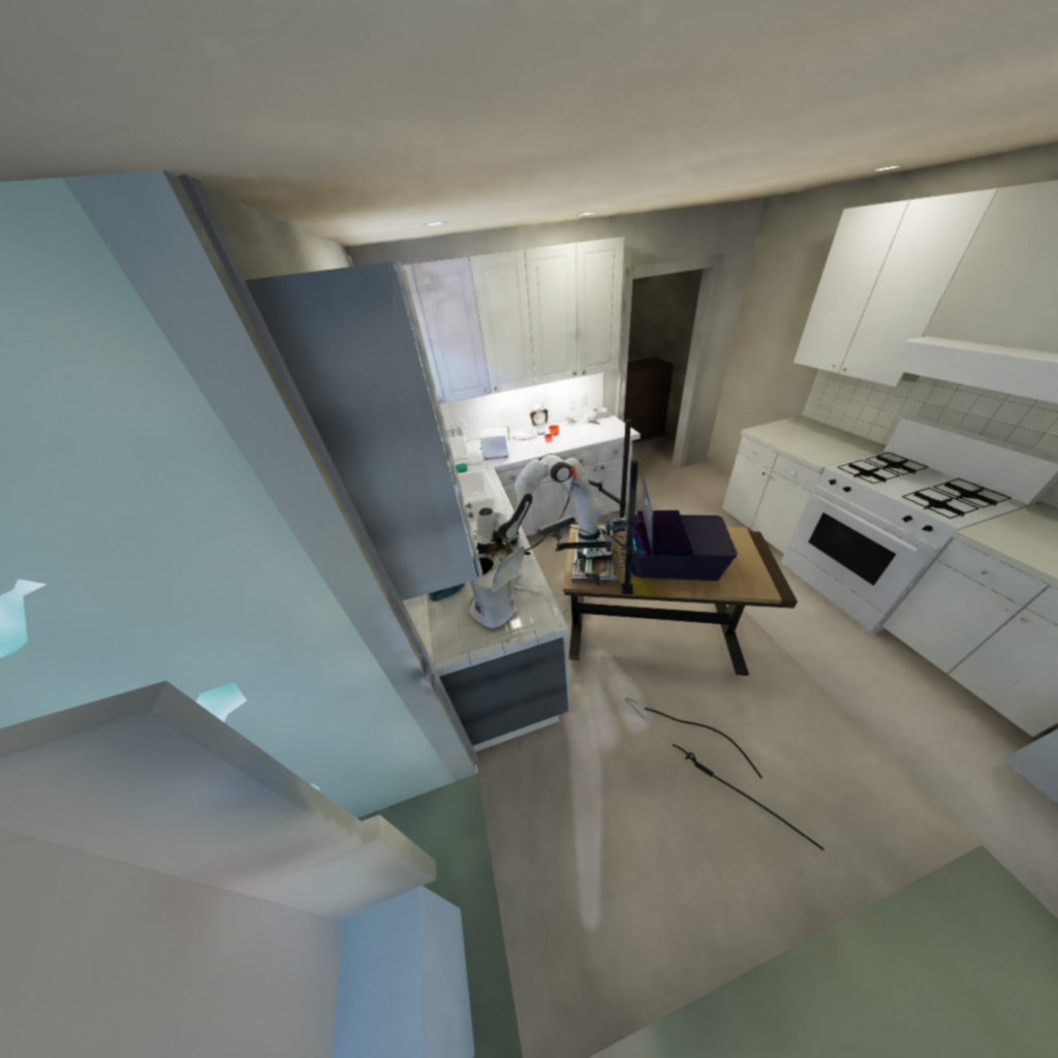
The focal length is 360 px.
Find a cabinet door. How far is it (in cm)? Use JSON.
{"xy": [548, 351], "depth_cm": 288.7}
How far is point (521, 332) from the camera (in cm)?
275.2
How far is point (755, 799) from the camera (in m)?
1.805
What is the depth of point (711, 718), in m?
2.123
